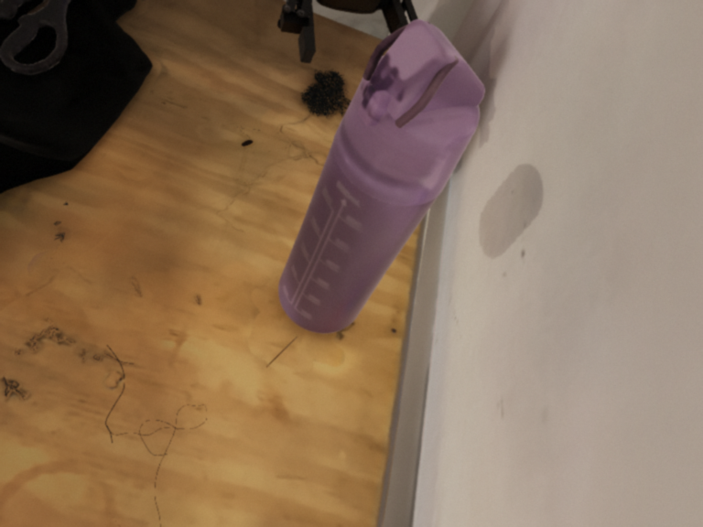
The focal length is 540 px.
Measured from the camera, the purple water bottle located at (x=360, y=223) is 311 mm away.
The black handled scissors located at (x=34, y=20) sits 474 mm from the camera.
The spot at pixel (x=399, y=73) lies at roughly 245 mm from the camera.
